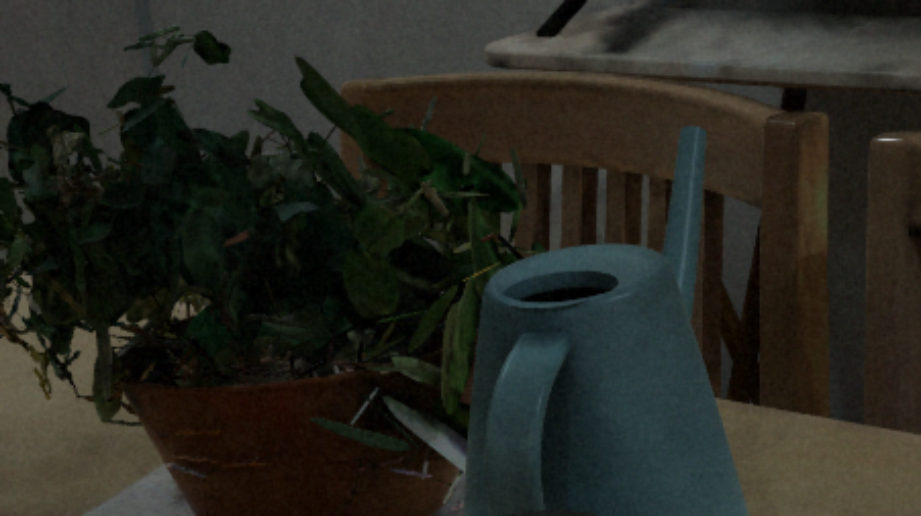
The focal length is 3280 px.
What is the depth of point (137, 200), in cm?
161.0
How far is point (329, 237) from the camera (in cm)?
167.6
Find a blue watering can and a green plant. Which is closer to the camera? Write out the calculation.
Blue watering can: pixel (595, 364), depth ≈ 144.7 cm
Green plant: pixel (376, 425), depth ≈ 164.6 cm
Comparison: 144.7 < 164.6
Closer to the camera: blue watering can
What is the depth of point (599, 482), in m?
1.451
